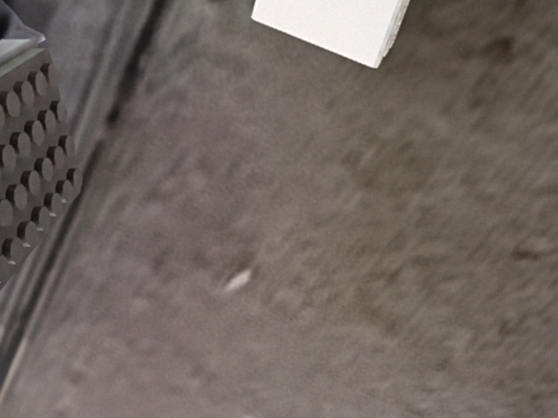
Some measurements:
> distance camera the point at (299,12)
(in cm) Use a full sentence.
The distance from the camera to the point at (299,12) is 15.6 cm.
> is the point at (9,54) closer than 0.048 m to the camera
No.
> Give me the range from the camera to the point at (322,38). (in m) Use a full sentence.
The range from the camera to the point at (322,38) is 0.157 m.
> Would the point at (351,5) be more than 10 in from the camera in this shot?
No.
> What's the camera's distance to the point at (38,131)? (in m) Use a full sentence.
From the viewpoint of this photo, the point at (38,131) is 0.087 m away.
